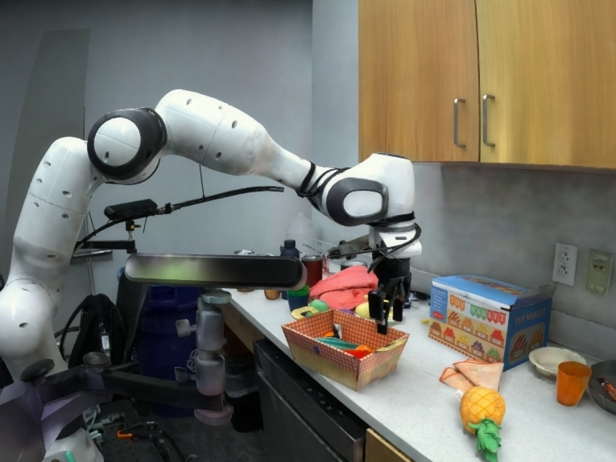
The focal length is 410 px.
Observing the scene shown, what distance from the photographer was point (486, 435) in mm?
560

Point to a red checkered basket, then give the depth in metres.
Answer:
(349, 375), 0.822 metres

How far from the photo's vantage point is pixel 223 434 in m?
1.963

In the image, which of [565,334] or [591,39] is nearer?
[591,39]

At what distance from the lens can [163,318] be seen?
6.475 ft

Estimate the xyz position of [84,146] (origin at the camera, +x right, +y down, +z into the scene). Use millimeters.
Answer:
(-357, -139, 574)

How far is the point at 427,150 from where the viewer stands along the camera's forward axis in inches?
36.78

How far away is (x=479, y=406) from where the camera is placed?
621mm

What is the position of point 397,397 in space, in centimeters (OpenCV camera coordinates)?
(18.7, 35.3, 79.7)

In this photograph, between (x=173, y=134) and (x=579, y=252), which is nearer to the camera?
(x=173, y=134)

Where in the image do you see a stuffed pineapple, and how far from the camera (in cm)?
(485, 424), 58.8 cm

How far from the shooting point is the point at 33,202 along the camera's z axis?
53.3 centimetres

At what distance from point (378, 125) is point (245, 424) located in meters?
1.660

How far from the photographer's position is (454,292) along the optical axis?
1.006m

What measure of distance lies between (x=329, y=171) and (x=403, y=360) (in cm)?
52.4

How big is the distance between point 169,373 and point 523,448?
6.222 ft

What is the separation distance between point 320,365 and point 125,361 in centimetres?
111.2

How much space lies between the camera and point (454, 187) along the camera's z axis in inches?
52.19

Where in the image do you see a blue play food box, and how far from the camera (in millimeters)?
[510,321], 842 millimeters

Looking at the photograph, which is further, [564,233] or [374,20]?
[374,20]
